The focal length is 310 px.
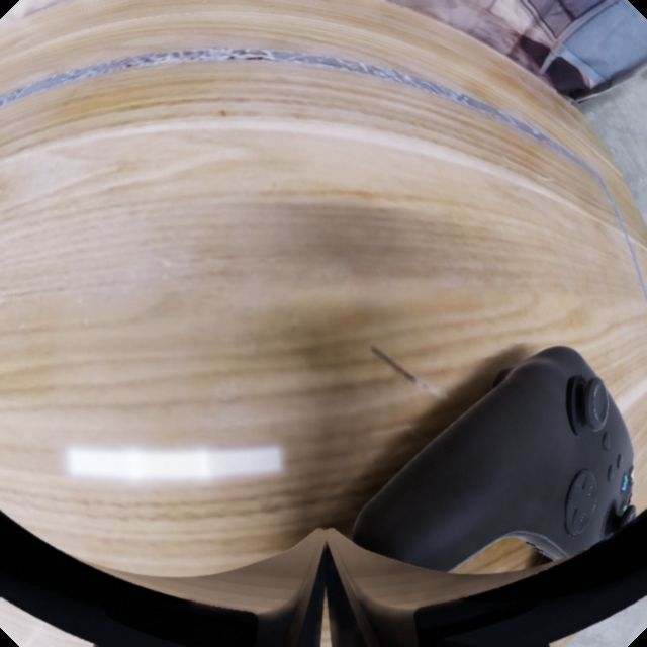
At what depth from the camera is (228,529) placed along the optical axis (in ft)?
0.262

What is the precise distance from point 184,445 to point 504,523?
0.097 metres

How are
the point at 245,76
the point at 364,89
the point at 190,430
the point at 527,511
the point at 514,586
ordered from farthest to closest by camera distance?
the point at 364,89
the point at 245,76
the point at 190,430
the point at 527,511
the point at 514,586

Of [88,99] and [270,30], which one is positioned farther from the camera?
[270,30]

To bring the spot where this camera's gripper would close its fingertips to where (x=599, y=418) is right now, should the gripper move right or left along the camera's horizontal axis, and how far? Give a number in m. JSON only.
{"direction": "right", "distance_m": 0.089}

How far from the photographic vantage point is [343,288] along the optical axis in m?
0.111

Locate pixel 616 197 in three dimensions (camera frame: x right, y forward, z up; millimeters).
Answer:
(415, 265, 179)

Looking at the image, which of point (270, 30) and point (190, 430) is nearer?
point (190, 430)

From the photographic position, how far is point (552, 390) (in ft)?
0.249

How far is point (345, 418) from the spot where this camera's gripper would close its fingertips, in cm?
4.2

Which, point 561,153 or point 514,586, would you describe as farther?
point 561,153

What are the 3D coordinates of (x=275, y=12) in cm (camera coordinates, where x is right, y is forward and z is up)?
(-4.1, 16.4, 26.8)

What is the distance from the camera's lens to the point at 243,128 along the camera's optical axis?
0.389 ft

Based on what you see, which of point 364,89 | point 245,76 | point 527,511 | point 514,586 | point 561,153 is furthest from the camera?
point 561,153

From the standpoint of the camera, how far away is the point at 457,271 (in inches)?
5.03

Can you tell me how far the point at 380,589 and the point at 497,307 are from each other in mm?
136

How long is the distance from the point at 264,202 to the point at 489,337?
11.2 cm

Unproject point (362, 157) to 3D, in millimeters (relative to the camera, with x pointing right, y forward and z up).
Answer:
(19, 131, 80)

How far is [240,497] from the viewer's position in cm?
8.4

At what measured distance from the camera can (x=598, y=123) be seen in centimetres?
36.0

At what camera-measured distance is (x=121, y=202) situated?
0.096m

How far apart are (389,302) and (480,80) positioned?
29.5 cm

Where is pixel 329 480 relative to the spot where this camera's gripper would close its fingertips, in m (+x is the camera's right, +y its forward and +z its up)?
(0.001, 0.009, 0.018)

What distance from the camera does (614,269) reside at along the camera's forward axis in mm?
194

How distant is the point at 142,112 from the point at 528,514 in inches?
8.73

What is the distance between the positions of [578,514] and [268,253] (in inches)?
5.61

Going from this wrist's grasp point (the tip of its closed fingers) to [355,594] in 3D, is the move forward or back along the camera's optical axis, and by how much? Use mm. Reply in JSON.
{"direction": "back", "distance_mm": 58}
